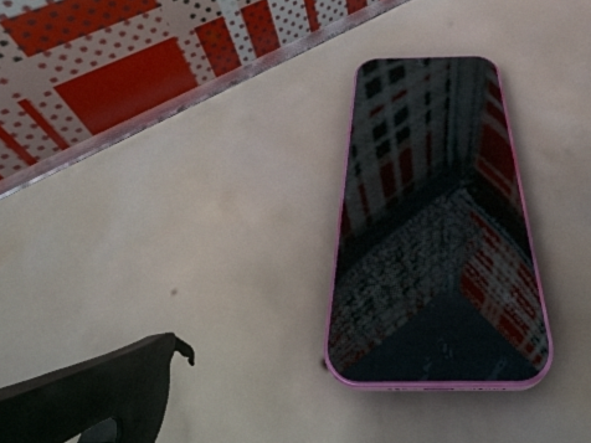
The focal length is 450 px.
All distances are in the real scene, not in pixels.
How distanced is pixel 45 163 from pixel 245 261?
6.81 inches

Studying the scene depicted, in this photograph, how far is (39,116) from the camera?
0.28m

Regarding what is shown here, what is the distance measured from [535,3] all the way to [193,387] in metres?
0.26

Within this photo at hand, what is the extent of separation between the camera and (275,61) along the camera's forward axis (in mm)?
309

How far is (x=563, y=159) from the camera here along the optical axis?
0.17 meters

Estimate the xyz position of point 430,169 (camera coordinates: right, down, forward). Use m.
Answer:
(0.055, -0.021, 0.174)

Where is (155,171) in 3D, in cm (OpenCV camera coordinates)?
(-5.7, -2.5, 21.9)

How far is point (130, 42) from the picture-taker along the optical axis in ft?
0.89

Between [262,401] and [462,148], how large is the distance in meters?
0.11

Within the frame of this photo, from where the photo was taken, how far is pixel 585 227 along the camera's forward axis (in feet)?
0.51

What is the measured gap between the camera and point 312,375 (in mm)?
160

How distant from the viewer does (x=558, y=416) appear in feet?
0.44

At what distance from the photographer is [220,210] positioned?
0.20 metres
